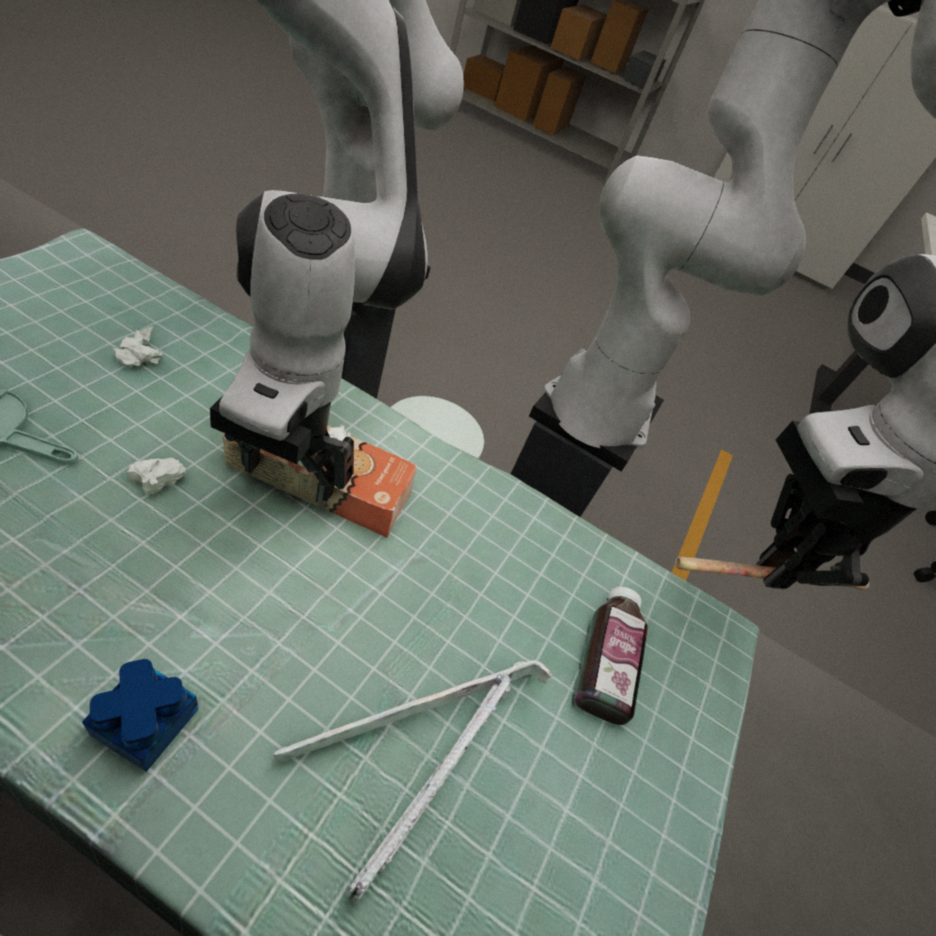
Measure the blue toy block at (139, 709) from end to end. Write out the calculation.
Actual size ≈ 7.4 cm
Opposite edges: (108, 747), (167, 677)
Apparent size = √((167 - 108)² + (747 - 677)²) = 92 px
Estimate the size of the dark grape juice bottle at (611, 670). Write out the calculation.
Actual size ≈ 14.5 cm
Opposite edges: (601, 719), (628, 598)
Apparent size = √((628 - 601)² + (719 - 598)²) = 124 px
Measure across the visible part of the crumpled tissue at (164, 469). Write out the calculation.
Actual size ≈ 5.7 cm
Opposite edges: (136, 481), (180, 463)
Apparent size = √((180 - 136)² + (481 - 463)²) = 48 px
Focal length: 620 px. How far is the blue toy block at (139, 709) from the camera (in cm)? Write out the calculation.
Distance from the camera = focal length · actual size / apparent size = 620 · 7.4 / 92 = 49.9 cm
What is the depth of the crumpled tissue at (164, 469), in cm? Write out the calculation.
Distance from the camera = focal length · actual size / apparent size = 620 · 5.7 / 48 = 73.6 cm
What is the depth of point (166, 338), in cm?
89.6
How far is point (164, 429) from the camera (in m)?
0.788
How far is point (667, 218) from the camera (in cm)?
72.9
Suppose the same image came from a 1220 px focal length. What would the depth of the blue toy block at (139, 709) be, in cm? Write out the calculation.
Distance from the camera = focal length · actual size / apparent size = 1220 · 7.4 / 92 = 98.1 cm
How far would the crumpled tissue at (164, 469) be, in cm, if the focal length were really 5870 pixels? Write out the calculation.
Distance from the camera = focal length · actual size / apparent size = 5870 · 5.7 / 48 = 697.1 cm
